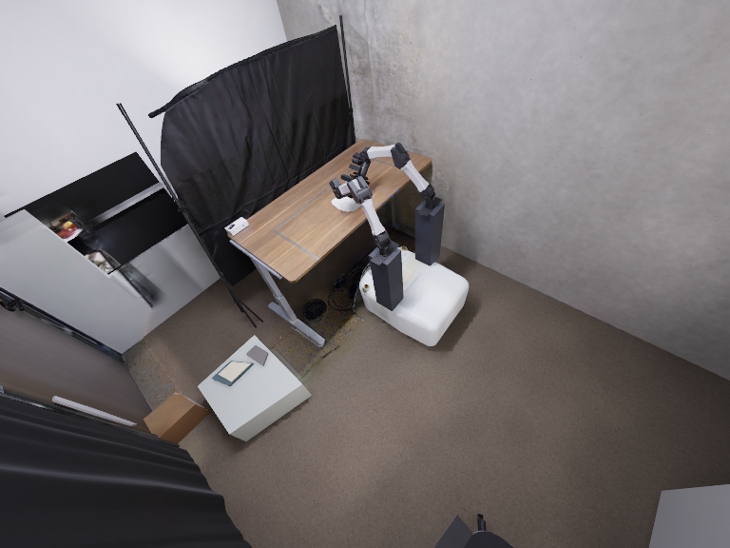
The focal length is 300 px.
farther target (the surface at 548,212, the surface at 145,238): the surface at 145,238
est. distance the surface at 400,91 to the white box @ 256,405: 7.8 ft
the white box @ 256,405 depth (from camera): 6.3 ft
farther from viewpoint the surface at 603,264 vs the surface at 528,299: the surface at 528,299
